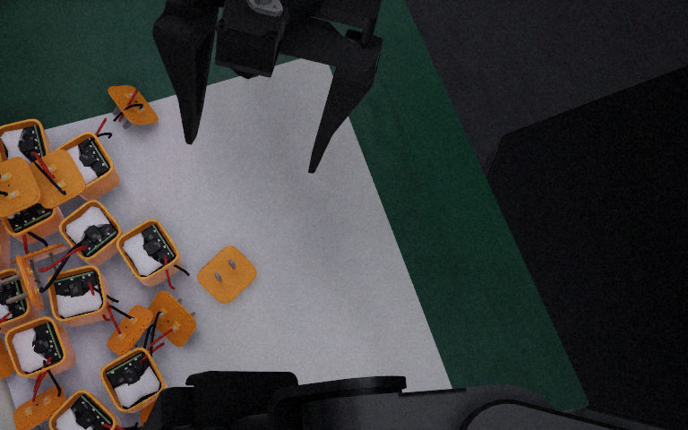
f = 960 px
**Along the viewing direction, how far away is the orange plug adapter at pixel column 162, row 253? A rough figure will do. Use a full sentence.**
Seen from the camera, the orange plug adapter at pixel column 162, row 253 lies at a depth of 24 inches.

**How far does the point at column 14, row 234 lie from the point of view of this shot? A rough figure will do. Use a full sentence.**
The picture puts the point at column 14, row 234 at a depth of 24 inches.

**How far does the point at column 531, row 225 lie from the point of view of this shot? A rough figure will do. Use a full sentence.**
The distance from the camera to the point at column 531, row 225 is 47 inches.

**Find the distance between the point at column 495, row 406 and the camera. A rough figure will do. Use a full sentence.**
The point at column 495, row 406 appears at a camera distance of 16 inches.

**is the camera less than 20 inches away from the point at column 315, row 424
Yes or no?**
yes

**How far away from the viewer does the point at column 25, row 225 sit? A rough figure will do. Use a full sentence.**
The range from the camera to the point at column 25, row 225 is 24 inches.

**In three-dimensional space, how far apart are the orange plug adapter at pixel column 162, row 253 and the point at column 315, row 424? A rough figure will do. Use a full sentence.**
Taking depth into account, the orange plug adapter at pixel column 162, row 253 and the point at column 315, row 424 are 9 inches apart.

